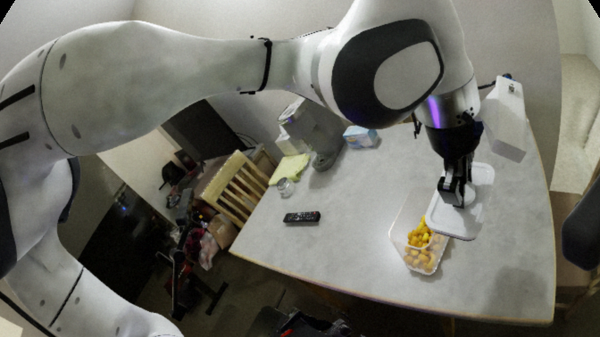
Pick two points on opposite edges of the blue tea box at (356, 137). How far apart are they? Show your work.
Physical size ≈ 15.6 cm
Edges: (343, 137), (379, 137)
Apparent size = 379 − 343 = 36 px
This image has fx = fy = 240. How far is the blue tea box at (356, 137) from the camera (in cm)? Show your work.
Distance from the camera = focal length × physical size / apparent size = 240 × 15.6 / 36 = 104.0 cm
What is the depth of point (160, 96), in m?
0.147
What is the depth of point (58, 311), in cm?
14.5
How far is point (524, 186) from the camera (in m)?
0.459
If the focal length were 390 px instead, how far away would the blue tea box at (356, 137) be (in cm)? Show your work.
Distance from the camera = focal length × physical size / apparent size = 390 × 15.6 / 36 = 169.0 cm
